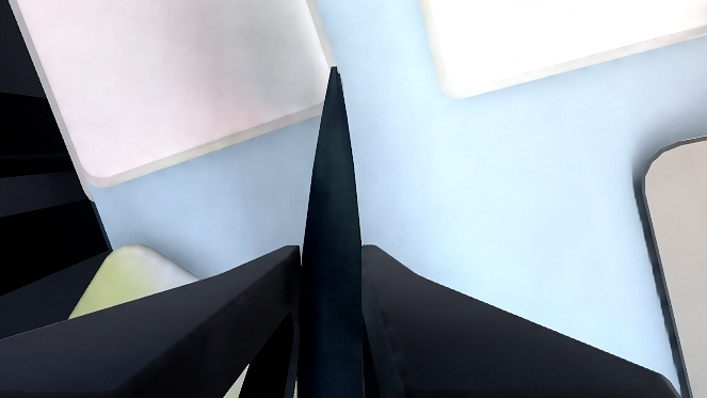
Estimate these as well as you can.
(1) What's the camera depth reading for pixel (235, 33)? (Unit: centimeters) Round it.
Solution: Roughly 16 cm from the viewpoint.
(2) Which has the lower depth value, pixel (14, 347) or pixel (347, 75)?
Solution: I'd say pixel (14, 347).
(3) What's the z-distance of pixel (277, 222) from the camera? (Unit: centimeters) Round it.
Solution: Approximately 17 cm.
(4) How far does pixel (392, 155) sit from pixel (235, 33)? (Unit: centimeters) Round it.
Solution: My estimate is 6 cm.
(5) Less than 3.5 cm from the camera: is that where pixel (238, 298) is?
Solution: no
